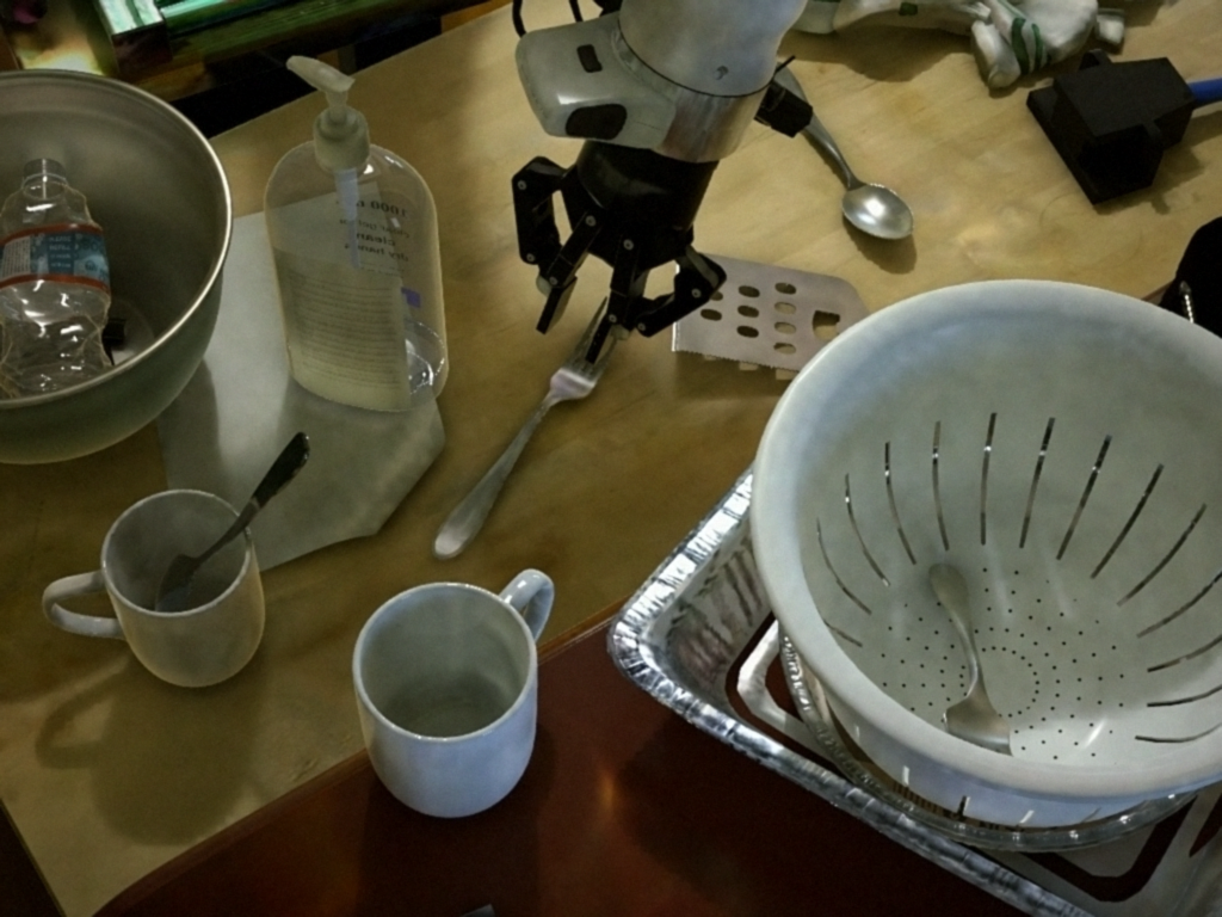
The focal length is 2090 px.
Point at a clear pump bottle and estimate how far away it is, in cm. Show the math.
Position in the image: (371, 281)
Edges: (274, 282), (440, 269)
Size in the image = √((440 − 274)² + (282 − 269)²) = 167 px
Real size ≈ 10.0 cm
Depth = focal length × real size / size in the image = 2090 × 10.0 / 167 = 125.1 cm
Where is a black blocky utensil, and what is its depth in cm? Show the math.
Position in the image: (1104, 110)
Edges: (1061, 157), (1181, 77)
Size in the image = √((1181 − 1061)² + (157 − 77)²) = 144 px
Real size ≈ 9.8 cm
Depth = focal length × real size / size in the image = 2090 × 9.8 / 144 = 142.2 cm
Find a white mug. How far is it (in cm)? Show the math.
Position in the image: (442, 648)
Edges: (428, 814), (459, 582)
Size in the image = √((459 − 428)² + (814 − 582)²) = 234 px
Real size ≈ 11.1 cm
Depth = focal length × real size / size in the image = 2090 × 11.1 / 234 = 99.1 cm
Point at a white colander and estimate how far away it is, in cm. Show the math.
Position in the image: (925, 373)
Edges: (985, 281), (985, 821)
Size in the image = 821 − 281 = 540 px
Real size ≈ 25.0 cm
Depth = focal length × real size / size in the image = 2090 × 25.0 / 540 = 96.8 cm
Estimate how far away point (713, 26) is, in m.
1.053
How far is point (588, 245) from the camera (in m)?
1.202
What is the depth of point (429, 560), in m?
1.268
